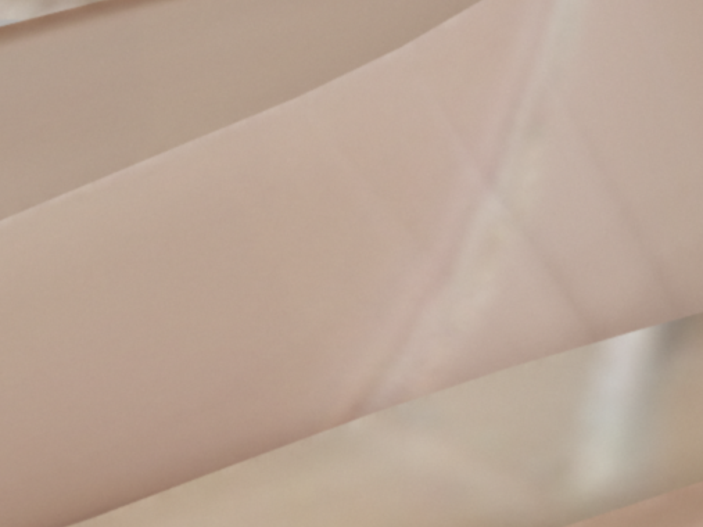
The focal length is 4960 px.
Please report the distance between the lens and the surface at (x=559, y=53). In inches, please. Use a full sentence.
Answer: Measured from the camera, the surface at (x=559, y=53) is 18 inches away.
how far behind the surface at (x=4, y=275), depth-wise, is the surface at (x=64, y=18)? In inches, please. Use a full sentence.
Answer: The surface at (x=64, y=18) is more remote from the camera than the surface at (x=4, y=275) by 4 inches.
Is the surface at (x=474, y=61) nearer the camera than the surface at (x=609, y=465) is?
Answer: no
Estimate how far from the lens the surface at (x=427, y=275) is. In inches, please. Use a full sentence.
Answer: The surface at (x=427, y=275) lies at roughly 17 inches from the camera.
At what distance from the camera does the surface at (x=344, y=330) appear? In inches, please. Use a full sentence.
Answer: The photo places the surface at (x=344, y=330) at a depth of 17 inches.
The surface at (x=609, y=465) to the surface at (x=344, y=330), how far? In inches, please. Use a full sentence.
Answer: Measured in 3D, the distance from the surface at (x=609, y=465) to the surface at (x=344, y=330) is 2 inches.
